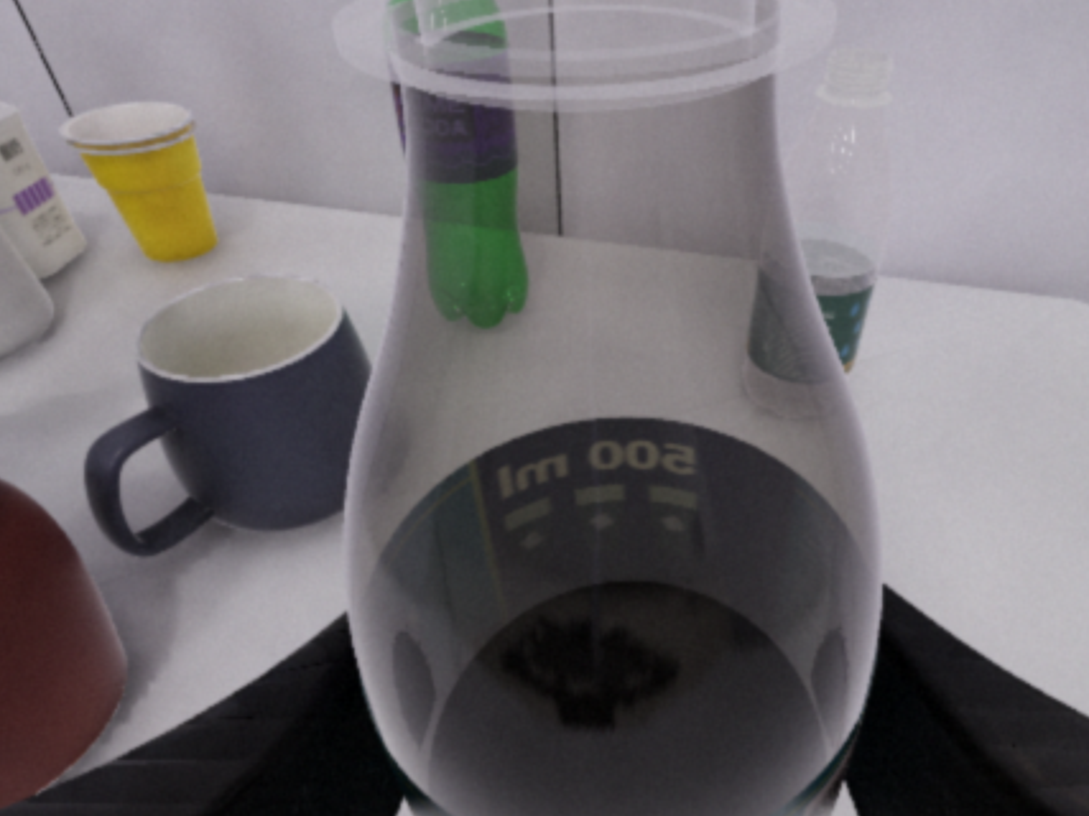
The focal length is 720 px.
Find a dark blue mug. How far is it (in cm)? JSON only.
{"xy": [284, 371], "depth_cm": 27.4}
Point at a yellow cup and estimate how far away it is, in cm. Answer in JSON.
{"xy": [121, 118], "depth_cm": 48.6}
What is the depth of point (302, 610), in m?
0.294
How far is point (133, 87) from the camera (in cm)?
55.1
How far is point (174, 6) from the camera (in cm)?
50.5
